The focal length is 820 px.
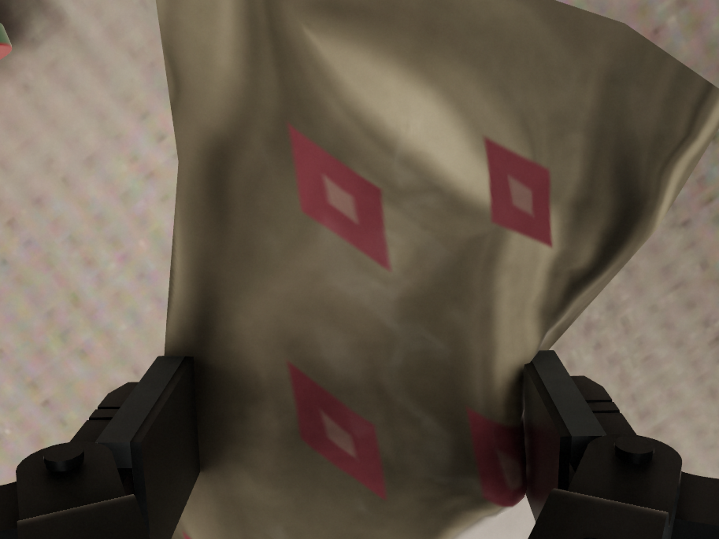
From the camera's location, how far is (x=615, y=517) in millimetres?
84

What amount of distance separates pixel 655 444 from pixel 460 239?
4.2cm

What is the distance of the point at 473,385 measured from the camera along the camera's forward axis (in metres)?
0.133

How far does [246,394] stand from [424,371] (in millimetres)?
32

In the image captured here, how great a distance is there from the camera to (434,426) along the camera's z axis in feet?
0.438

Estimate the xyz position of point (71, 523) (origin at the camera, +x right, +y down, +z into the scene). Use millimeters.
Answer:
(-30, 26, 85)

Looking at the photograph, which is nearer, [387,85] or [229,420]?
[387,85]

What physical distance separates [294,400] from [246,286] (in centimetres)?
2.1

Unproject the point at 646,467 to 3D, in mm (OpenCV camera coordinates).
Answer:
(36, 25, 103)

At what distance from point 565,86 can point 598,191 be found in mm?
19

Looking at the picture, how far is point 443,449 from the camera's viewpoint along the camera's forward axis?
13.4 centimetres

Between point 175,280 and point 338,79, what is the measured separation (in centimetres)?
4.8

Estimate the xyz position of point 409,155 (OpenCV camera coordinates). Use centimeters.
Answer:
(0.7, -1.7, 12.3)

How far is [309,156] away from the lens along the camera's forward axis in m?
0.128

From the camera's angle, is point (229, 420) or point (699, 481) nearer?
point (699, 481)

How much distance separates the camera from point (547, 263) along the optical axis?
0.137 metres

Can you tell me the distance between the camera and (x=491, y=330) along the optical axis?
13.5 centimetres

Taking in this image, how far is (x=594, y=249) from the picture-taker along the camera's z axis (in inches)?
5.51

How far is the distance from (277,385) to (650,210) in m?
0.072

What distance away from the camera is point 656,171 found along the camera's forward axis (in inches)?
5.50

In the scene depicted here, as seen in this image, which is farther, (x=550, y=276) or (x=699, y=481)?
(x=550, y=276)
